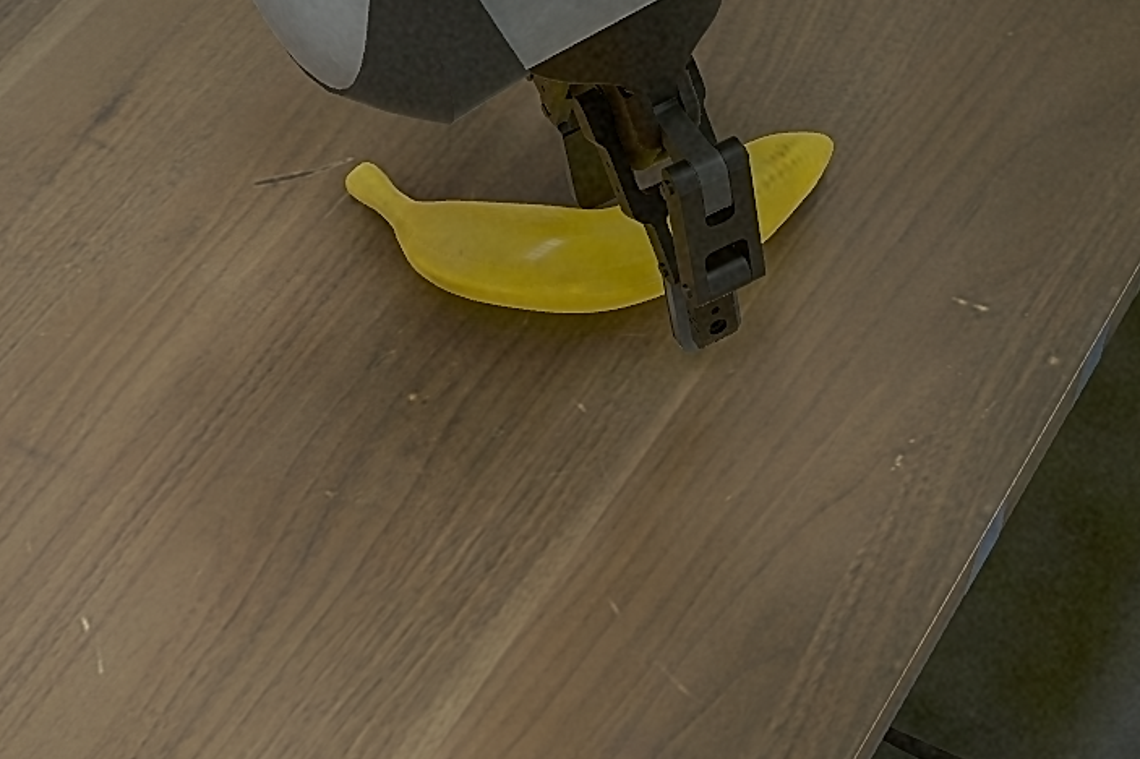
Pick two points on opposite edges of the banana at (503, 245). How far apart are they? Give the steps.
True size ≈ 3.5 cm
Edge pixels: (493, 304), (511, 202)
Size in the image = √((511 - 493)² + (304 - 202)²) = 104 px
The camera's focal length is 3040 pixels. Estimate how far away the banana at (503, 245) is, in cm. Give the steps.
Depth = focal length · true size / size in the image = 3040 · 3.5 / 104 = 102.3 cm
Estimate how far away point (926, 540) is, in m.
0.972
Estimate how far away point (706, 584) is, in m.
0.955
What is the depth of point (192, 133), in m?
1.097
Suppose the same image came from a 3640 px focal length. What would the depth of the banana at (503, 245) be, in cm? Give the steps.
Depth = focal length · true size / size in the image = 3640 · 3.5 / 104 = 122.5 cm
